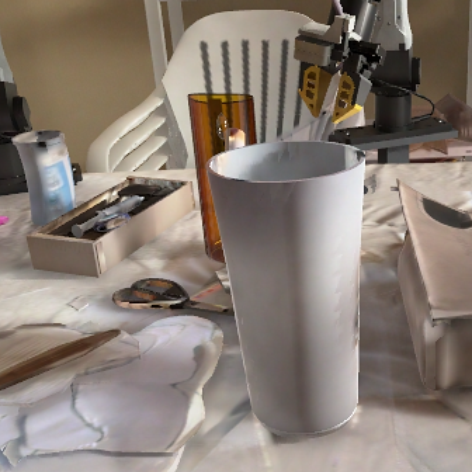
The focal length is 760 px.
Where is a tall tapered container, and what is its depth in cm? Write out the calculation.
Position in the image: (287, 304)
Endpoints: (285, 140), (285, 436)
Size in the image = 436 − 140 = 296 px
Real size ≈ 21.5 cm
Distance from the camera = focal length × real size / size in the image = 760 × 21.5 / 296 = 55.2 cm
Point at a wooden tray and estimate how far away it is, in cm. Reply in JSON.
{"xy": [110, 246], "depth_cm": 84.4}
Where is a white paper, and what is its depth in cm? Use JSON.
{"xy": [37, 434], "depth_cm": 55.6}
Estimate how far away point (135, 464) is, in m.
0.53
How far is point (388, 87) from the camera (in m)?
1.27
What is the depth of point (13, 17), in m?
2.35
